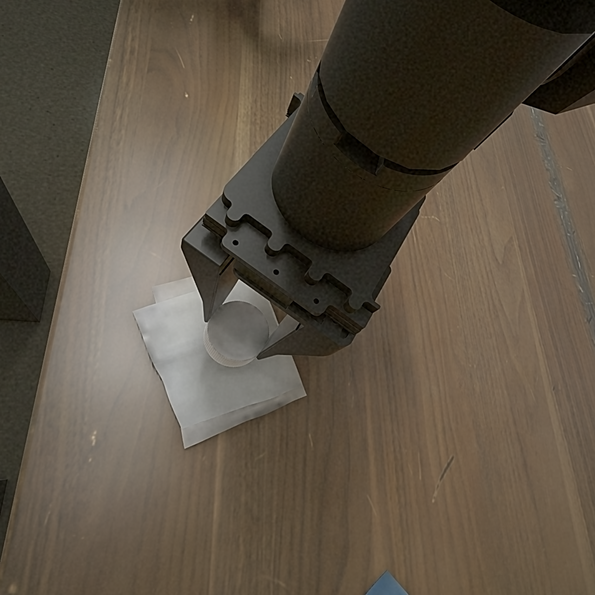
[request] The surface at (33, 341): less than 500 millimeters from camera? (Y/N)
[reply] N
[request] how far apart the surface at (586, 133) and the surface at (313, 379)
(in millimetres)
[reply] 493
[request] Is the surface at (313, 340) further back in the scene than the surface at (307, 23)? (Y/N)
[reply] N
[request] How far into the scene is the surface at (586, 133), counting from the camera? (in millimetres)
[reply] 528
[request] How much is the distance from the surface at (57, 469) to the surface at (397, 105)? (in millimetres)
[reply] 254
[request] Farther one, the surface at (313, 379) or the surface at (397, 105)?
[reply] surface at (313, 379)
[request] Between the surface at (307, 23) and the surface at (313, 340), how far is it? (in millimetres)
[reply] 387
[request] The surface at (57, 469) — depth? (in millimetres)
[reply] 238
